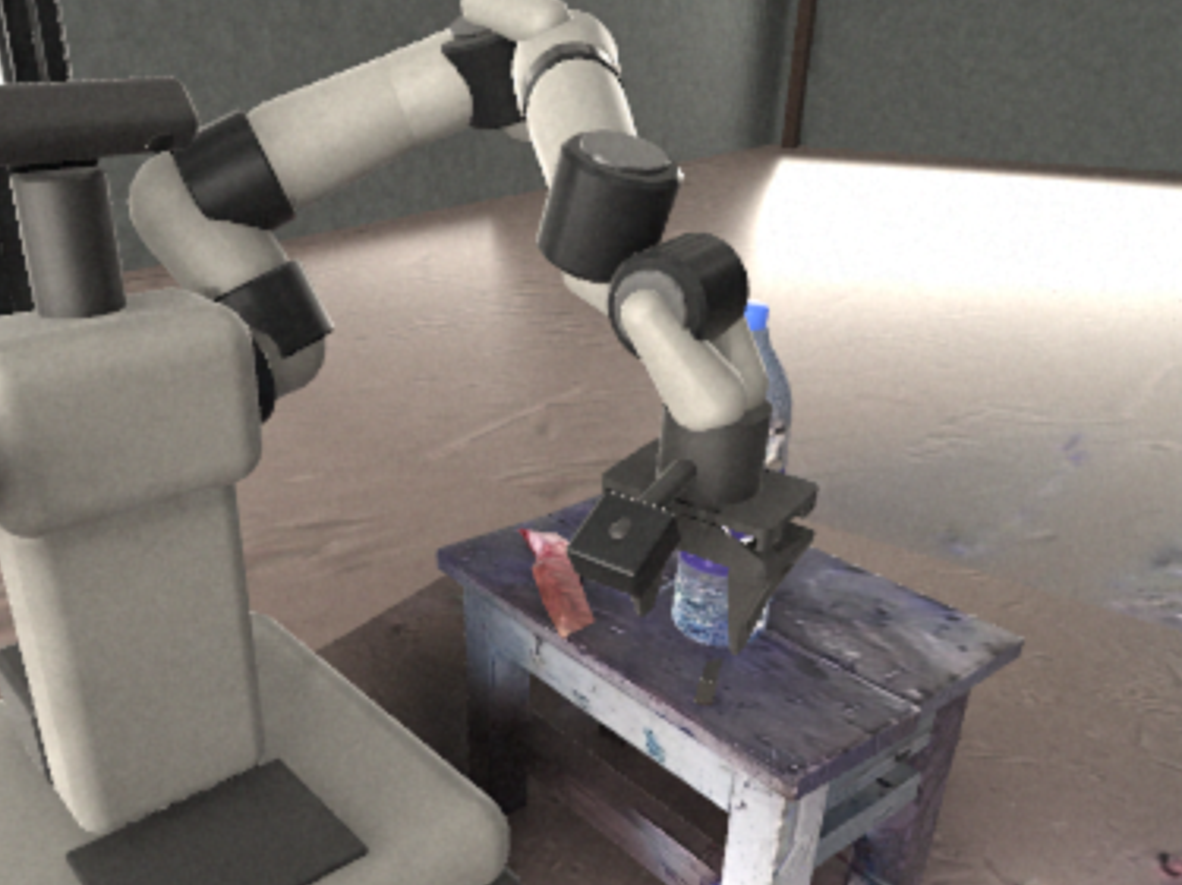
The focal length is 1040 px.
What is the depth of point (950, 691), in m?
0.817
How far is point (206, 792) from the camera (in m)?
0.907
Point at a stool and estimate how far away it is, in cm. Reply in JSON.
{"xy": [890, 694], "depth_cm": 81.3}
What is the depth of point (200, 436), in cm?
72.5
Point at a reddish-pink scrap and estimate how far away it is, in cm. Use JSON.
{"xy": [550, 577], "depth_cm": 93.6}
